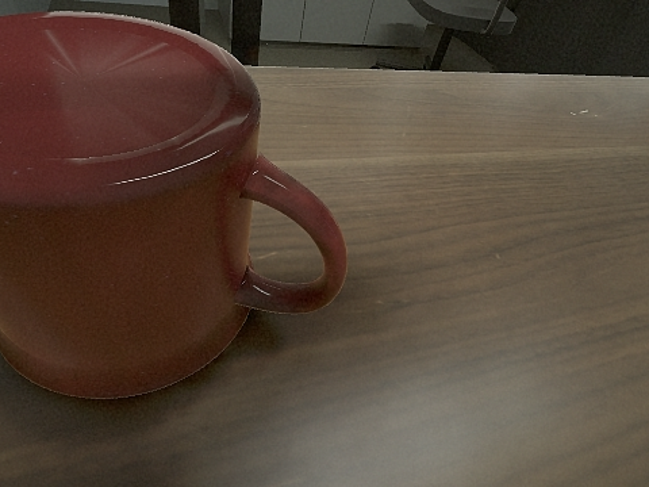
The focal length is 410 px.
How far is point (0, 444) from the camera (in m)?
0.112
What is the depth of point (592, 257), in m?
0.206
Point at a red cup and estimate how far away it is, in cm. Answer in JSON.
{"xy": [68, 142], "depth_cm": 8.0}
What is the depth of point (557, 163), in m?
0.264
